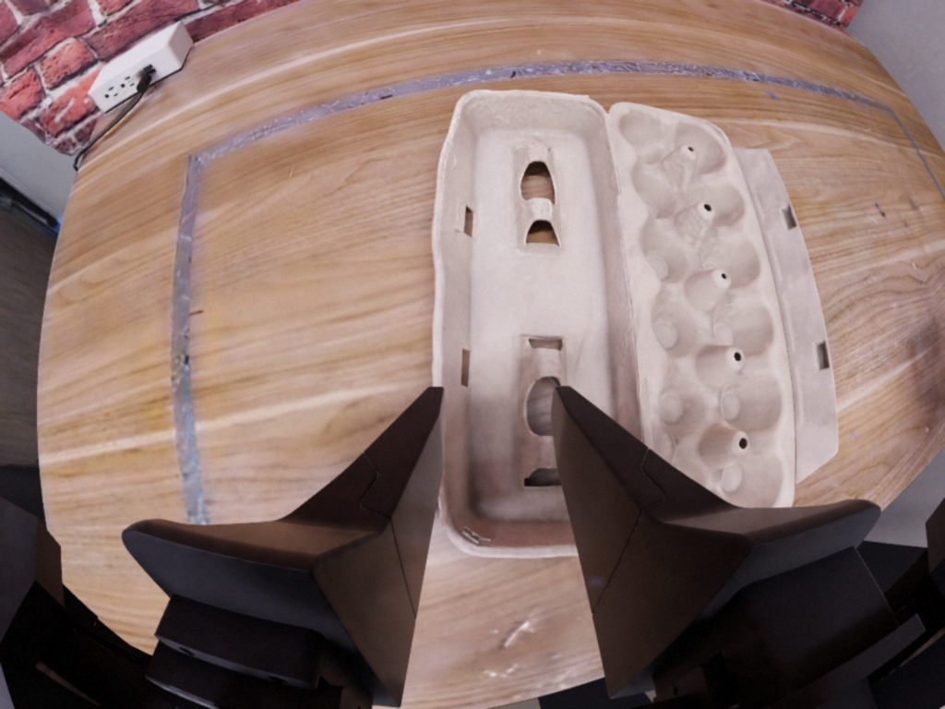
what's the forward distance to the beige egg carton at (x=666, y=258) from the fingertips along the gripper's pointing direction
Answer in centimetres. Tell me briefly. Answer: 16.4 cm.
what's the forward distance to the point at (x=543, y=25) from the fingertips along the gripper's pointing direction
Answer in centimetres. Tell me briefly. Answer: 36.2 cm.
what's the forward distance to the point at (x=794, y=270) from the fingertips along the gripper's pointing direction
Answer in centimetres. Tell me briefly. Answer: 11.6 cm.
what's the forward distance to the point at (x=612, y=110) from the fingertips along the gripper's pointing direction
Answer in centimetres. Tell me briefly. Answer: 21.4 cm.
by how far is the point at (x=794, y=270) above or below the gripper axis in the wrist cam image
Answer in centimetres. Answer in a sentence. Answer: The point at (x=794, y=270) is 1.2 cm up.
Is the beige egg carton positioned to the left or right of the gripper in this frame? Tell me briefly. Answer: Right, judging by the image.
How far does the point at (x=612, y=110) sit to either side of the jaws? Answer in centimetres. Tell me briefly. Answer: 9.4 cm to the right, roughly.
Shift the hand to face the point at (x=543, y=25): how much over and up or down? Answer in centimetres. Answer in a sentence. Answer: Move 6.7 cm to the right and 20.7 cm up to align with the point at (x=543, y=25).
